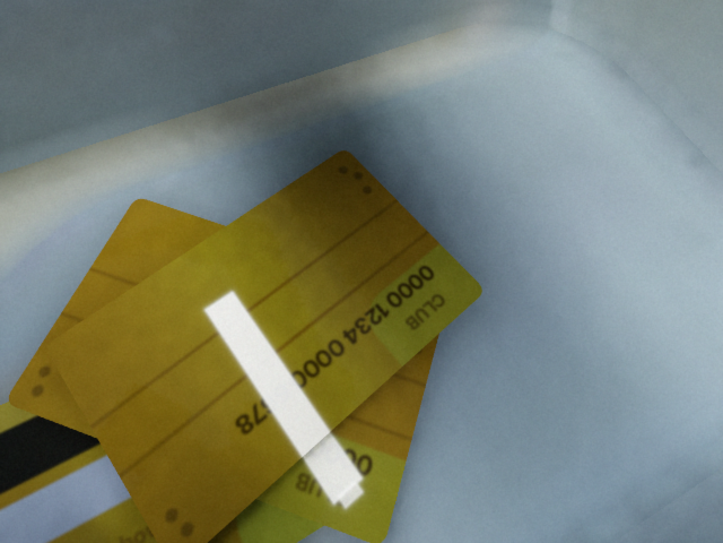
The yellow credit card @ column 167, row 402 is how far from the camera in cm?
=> 8.0 centimetres
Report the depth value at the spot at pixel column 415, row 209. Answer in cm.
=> 10.8 centimetres
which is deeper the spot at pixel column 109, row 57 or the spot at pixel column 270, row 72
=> the spot at pixel column 270, row 72
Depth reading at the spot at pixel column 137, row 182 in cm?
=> 10.6 centimetres
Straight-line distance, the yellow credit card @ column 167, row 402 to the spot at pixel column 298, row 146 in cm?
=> 7.7 centimetres
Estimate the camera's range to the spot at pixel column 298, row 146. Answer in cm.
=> 11.3 centimetres
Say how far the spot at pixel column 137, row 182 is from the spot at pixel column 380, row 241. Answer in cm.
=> 7.2 centimetres
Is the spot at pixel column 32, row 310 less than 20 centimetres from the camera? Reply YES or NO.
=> YES
